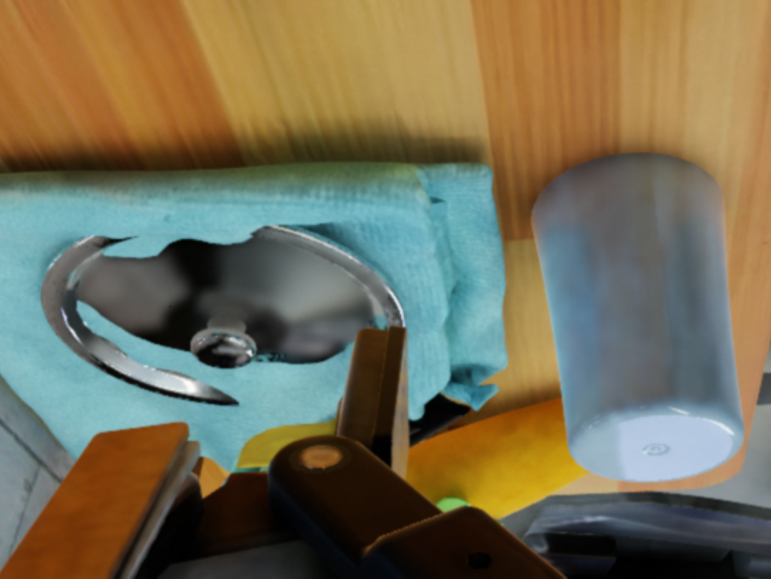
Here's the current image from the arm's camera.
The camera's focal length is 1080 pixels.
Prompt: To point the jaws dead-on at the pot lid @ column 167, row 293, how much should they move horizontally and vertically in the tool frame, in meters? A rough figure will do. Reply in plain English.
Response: Aligning the claw with the pot lid @ column 167, row 293 in the gripper's own frame takes 0.11 meters to the left and 0.03 meters down.

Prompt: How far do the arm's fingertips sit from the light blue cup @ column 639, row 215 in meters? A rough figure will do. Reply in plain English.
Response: Distance from the claw tips to the light blue cup @ column 639, row 215 is estimated at 0.08 meters.

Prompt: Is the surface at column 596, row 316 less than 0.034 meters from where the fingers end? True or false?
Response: false

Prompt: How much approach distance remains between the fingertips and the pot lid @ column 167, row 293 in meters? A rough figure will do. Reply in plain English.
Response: The along-axis distance from the fingertips to the pot lid @ column 167, row 293 works out to 0.11 meters.

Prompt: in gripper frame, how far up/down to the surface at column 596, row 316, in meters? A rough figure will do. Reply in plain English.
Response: The up/down move of the end effector in its own frame that lines it up with the surface at column 596, row 316 is 0.02 meters down.

